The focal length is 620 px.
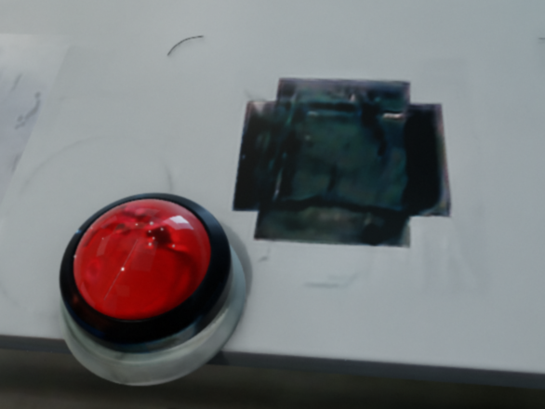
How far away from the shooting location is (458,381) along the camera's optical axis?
0.378 metres

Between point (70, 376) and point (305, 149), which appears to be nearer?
point (305, 149)

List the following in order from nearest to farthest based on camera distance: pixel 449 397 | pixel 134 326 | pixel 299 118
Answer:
pixel 134 326 → pixel 299 118 → pixel 449 397

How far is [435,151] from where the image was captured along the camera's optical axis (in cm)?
45.1

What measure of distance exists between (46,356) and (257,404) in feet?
1.342

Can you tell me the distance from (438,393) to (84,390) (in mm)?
635

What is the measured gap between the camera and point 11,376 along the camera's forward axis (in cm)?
113.8

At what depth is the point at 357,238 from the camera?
41.2 centimetres

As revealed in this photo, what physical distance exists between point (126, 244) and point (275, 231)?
0.370 ft

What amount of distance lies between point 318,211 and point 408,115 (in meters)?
0.113

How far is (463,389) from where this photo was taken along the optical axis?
3.572 ft

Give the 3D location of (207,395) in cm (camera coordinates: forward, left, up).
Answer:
(110.2, 11.6, -34.2)

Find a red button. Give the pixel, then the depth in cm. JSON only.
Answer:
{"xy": [181, 285], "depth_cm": 34.3}

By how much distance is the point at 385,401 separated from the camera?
1.083 metres

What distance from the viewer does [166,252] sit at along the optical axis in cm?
34.2

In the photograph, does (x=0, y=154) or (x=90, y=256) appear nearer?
(x=90, y=256)

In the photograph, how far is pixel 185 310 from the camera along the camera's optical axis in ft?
1.129

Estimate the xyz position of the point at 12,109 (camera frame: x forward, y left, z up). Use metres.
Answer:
(0.493, 0.207, 0.076)
